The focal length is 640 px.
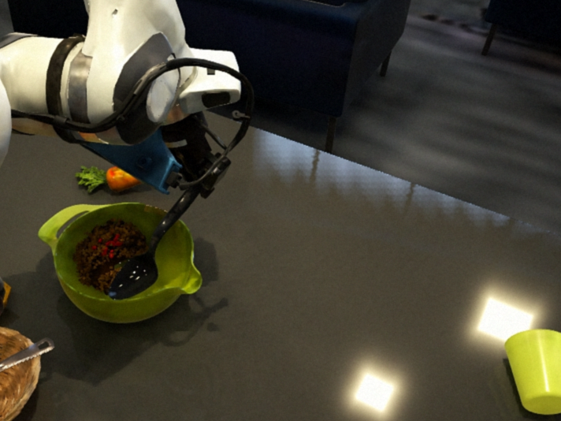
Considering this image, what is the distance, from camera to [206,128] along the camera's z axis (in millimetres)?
711

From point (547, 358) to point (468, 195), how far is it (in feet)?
6.112

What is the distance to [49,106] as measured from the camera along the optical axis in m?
0.566

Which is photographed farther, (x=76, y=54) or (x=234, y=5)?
(x=234, y=5)

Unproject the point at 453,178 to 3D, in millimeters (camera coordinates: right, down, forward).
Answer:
(706, -131, 2669)

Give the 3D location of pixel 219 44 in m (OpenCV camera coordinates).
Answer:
(-0.244, -0.663, 2.534)

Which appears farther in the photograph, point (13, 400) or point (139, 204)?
point (139, 204)

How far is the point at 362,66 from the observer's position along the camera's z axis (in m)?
2.605

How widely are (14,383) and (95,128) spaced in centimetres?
39.0

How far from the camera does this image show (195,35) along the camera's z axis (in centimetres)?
254.7

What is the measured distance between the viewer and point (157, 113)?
59.4 centimetres

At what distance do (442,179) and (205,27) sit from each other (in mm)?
1138

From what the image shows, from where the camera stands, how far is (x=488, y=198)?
8.495 feet

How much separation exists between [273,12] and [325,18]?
19.9 centimetres

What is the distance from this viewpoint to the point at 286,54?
245.5 cm

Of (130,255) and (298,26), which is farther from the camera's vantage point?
(298,26)

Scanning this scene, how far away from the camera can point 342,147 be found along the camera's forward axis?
277.6 centimetres
